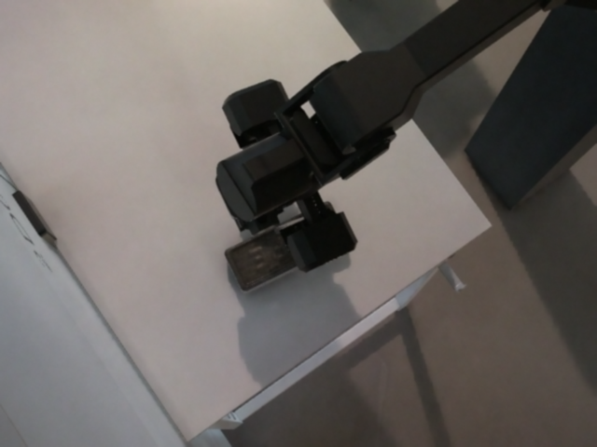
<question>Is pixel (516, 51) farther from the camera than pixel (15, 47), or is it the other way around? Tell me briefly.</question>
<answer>Pixel (516, 51), by depth.</answer>
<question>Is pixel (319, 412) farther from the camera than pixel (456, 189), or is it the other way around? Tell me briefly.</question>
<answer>Pixel (319, 412), by depth.</answer>
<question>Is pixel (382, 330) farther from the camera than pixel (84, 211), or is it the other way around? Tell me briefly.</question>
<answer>Pixel (382, 330), by depth.</answer>
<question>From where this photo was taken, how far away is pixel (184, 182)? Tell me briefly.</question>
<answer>Close to 115.8 centimeters.</answer>
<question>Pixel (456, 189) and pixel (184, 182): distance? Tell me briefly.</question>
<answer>roughly 30.0 centimeters</answer>
